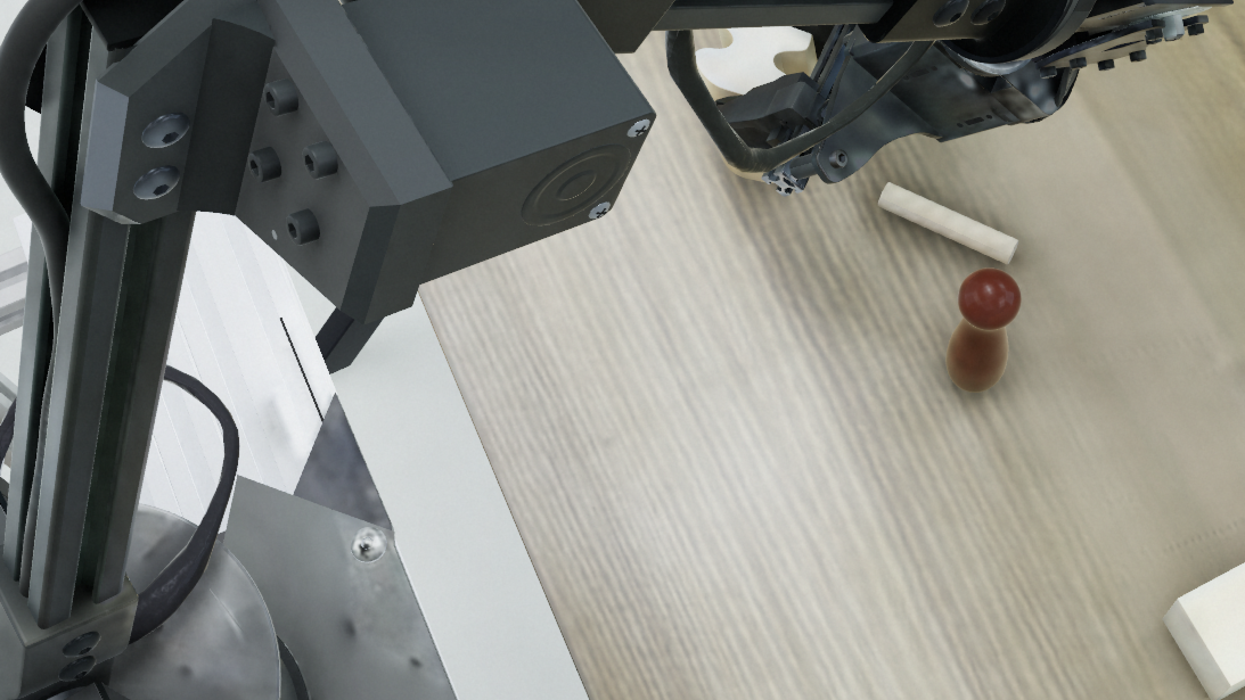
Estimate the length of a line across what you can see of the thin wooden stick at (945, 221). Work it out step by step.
Real size ≈ 4.8 cm
Opposite edges: (881, 193), (1013, 252)
Apparent size = √((1013 − 881)² + (252 − 193)²) = 145 px
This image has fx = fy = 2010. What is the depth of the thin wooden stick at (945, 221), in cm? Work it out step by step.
Distance from the camera = focal length × real size / apparent size = 2010 × 4.8 / 145 = 66.5 cm
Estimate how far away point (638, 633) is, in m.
0.620
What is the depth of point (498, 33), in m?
0.301
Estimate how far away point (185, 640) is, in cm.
52.7
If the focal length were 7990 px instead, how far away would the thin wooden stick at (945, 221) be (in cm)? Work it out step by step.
Distance from the camera = focal length × real size / apparent size = 7990 × 4.8 / 145 = 264.5 cm
